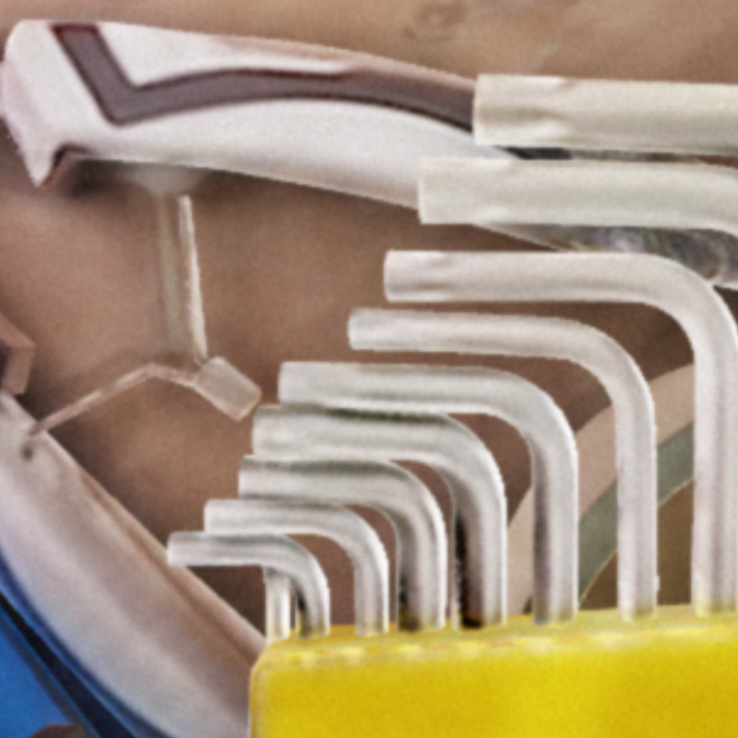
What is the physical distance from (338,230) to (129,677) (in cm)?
6.2

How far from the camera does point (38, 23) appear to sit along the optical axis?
0.155 meters

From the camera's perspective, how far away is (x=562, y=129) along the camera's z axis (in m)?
0.115

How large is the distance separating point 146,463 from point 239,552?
58 millimetres

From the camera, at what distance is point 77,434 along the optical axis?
17.3 cm

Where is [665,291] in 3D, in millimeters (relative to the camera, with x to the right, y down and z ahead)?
(27, -7, 111)

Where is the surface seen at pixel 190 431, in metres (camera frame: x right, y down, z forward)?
(-0.024, 0.008, 0.171)

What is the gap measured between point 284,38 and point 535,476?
8.1 cm

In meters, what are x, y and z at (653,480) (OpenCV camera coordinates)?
(0.026, 0.010, 0.112)

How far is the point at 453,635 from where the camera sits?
0.113m

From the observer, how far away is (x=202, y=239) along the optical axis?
169 mm

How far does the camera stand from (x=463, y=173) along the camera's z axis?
11.2 centimetres

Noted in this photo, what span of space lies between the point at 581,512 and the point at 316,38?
0.080m

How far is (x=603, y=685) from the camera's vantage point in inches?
4.26

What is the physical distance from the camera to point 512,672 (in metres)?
0.109

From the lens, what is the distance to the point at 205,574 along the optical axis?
172mm

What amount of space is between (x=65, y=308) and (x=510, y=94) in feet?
0.263
